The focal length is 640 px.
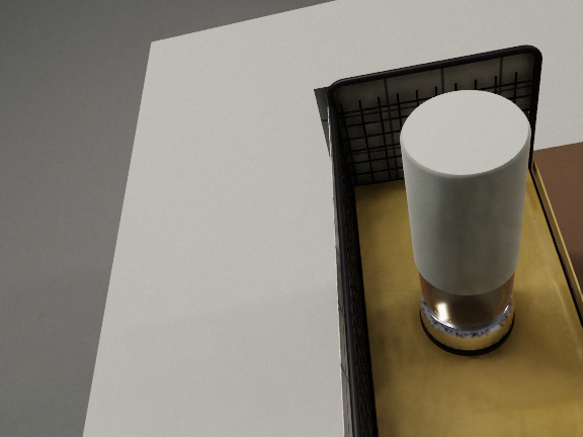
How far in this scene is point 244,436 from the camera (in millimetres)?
619

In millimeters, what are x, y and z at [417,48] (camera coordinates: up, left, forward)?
(245, -180, 930)

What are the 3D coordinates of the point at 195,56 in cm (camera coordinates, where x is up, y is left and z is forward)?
(26.5, 15.6, 103.9)

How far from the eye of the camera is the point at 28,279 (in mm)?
1833

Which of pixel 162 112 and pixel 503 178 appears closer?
pixel 503 178

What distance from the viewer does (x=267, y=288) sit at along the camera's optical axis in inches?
28.42

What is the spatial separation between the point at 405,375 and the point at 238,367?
25.0cm

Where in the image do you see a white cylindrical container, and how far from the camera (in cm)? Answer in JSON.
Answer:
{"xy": [484, 178], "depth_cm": 31.9}

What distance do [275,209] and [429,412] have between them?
0.40 meters

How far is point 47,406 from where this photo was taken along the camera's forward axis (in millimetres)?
1555

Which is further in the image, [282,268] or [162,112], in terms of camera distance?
[162,112]

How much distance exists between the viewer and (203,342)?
695 mm

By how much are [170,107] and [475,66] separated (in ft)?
1.90

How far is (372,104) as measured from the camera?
521 millimetres

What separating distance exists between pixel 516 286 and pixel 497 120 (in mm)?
193

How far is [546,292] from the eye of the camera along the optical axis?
0.48 m

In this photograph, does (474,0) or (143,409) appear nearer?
(143,409)

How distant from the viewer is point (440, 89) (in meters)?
0.51
